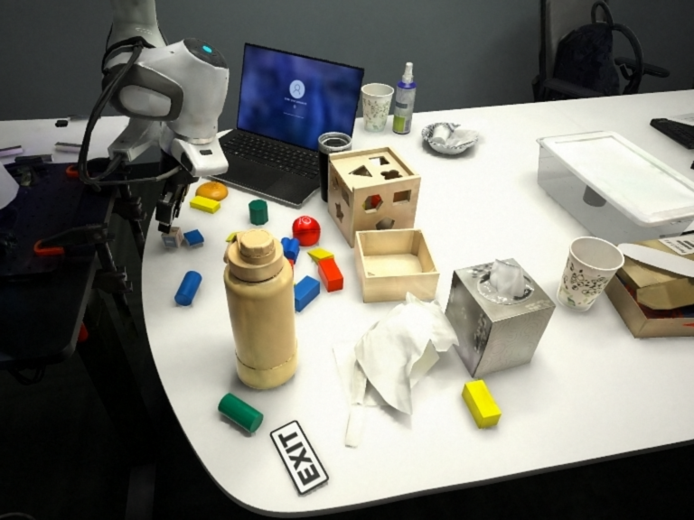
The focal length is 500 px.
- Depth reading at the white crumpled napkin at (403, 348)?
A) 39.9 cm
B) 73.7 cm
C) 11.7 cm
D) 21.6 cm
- B
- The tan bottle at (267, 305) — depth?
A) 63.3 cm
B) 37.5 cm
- A
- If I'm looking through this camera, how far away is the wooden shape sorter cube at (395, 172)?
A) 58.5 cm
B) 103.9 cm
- B
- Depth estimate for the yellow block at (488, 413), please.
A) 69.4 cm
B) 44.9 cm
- A
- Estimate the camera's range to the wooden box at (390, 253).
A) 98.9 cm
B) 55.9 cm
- A
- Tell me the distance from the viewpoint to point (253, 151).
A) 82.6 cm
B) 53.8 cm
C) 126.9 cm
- C
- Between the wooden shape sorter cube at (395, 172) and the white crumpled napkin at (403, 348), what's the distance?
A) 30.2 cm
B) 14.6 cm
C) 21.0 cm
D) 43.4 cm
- D
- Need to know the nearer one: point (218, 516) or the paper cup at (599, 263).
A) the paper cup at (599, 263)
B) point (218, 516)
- A
